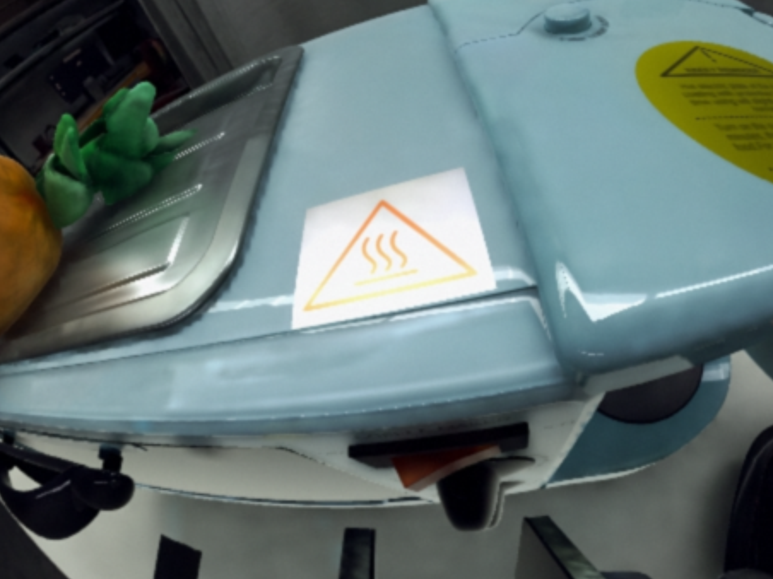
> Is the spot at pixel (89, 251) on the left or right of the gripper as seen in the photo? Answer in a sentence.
Relative to the gripper, the spot at pixel (89, 251) is on the left.
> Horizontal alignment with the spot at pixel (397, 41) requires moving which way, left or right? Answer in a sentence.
With the gripper as reference, the spot at pixel (397, 41) sits to the left.
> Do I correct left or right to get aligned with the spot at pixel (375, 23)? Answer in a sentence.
In the photo, the spot at pixel (375, 23) is found to the left of the gripper.
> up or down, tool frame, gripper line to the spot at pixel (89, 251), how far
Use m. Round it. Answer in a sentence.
On the wrist cam picture, the spot at pixel (89, 251) is away from where the fingers aim, vertically, by 0.08 m up.
